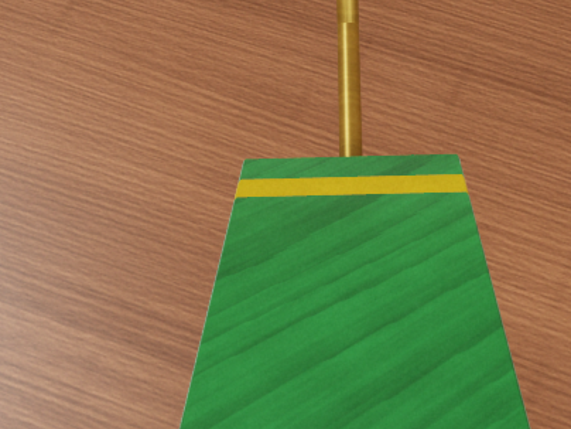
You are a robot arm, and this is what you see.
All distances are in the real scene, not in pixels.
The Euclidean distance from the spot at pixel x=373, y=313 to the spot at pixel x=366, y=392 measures 14 mm.
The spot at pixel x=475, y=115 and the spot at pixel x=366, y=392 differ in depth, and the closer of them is the spot at pixel x=366, y=392.
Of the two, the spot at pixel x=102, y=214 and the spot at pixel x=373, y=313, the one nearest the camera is the spot at pixel x=373, y=313.
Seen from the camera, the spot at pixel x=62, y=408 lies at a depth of 381 mm.
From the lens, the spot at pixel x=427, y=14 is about 446 mm away.
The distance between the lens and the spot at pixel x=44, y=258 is 408 mm.
